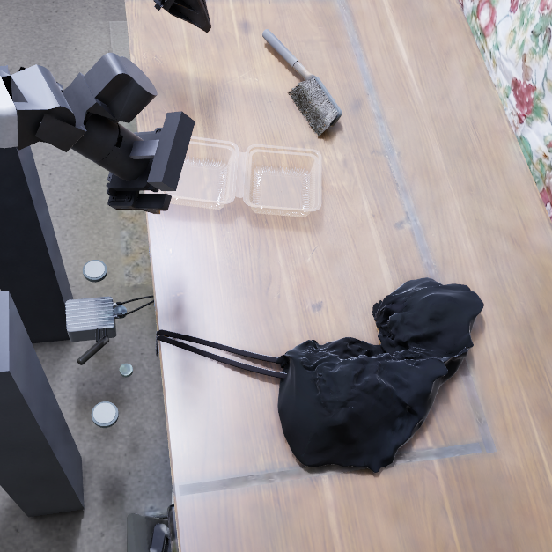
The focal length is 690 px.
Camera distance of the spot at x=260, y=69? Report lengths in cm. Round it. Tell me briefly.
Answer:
Estimated at 142 cm.
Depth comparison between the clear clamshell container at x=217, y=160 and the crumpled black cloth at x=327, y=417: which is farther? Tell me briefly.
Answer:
The clear clamshell container, it's more distant.
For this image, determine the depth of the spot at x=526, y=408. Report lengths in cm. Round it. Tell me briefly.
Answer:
108 cm or so.
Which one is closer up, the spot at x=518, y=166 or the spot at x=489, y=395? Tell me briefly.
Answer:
Going with the spot at x=489, y=395.
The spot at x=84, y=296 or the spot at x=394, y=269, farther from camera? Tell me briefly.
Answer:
The spot at x=84, y=296 is farther.
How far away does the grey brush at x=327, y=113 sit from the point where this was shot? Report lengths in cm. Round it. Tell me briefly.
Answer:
132 cm or so.
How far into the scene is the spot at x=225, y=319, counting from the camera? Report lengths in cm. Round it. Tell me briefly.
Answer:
About 110 cm from the camera.
